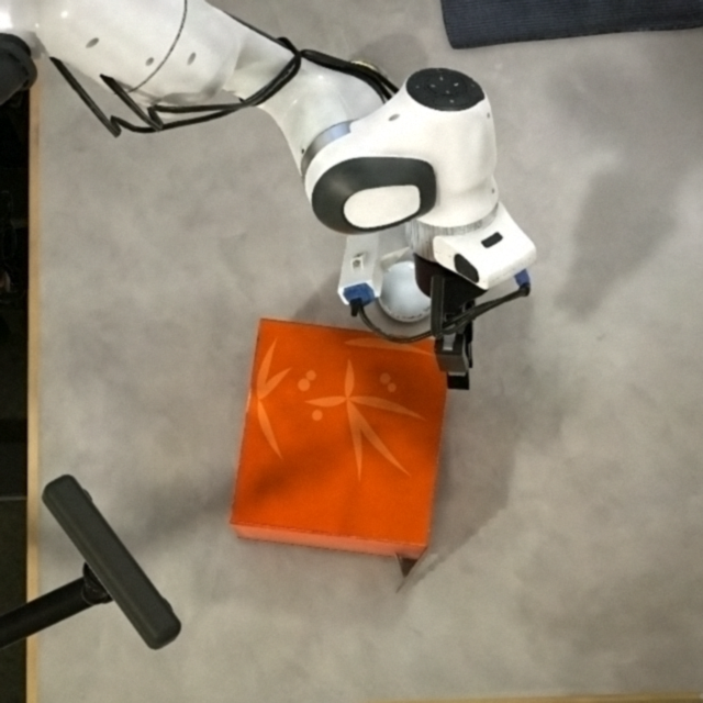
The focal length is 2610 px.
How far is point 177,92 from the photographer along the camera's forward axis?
2210mm

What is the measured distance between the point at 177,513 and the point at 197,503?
23mm

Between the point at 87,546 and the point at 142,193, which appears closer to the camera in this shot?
the point at 87,546

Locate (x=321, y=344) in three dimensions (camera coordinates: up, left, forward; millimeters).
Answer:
(7, 30, 2626)

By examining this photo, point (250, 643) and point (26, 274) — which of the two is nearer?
point (250, 643)

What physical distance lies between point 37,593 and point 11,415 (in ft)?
2.780

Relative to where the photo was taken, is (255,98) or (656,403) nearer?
(255,98)

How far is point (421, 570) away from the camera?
8.772 feet

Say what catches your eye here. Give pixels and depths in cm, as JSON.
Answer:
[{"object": "orange box", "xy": [368, 437], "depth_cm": 260.2}]

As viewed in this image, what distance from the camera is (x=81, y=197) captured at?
277.7cm

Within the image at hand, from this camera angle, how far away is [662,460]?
106.17 inches

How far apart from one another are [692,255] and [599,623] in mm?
404

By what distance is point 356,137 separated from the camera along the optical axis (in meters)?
2.337

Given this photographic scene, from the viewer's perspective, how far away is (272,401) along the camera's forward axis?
102.90 inches

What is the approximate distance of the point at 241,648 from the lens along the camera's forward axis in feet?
8.720

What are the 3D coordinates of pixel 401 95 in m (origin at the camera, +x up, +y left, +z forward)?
(0.230, -0.045, 2.338)

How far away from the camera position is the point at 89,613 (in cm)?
267.0

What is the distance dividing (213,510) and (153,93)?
2.030ft
